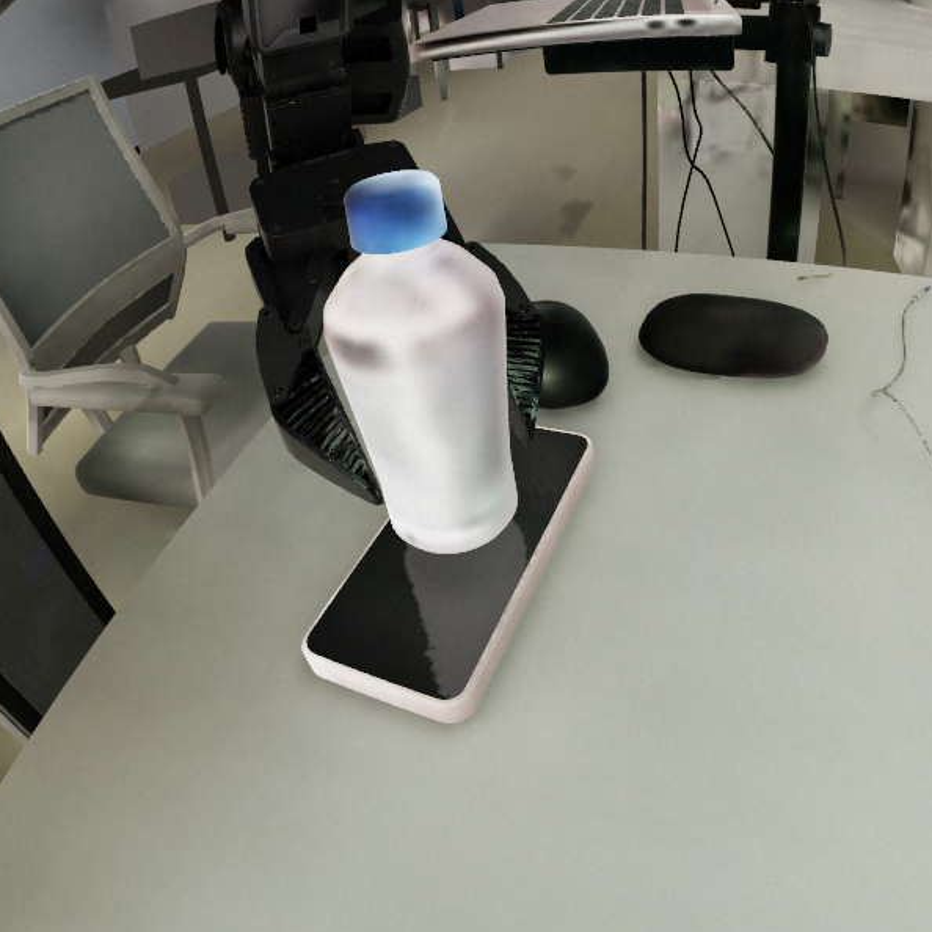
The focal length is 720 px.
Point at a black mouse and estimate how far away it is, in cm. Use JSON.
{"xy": [711, 338], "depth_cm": 41.6}
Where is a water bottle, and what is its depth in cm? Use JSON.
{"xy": [425, 292], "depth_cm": 22.0}
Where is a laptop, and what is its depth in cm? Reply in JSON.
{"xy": [662, 11], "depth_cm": 52.1}
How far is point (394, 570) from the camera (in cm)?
29.4
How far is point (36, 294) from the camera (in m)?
0.855
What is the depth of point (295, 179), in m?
0.304
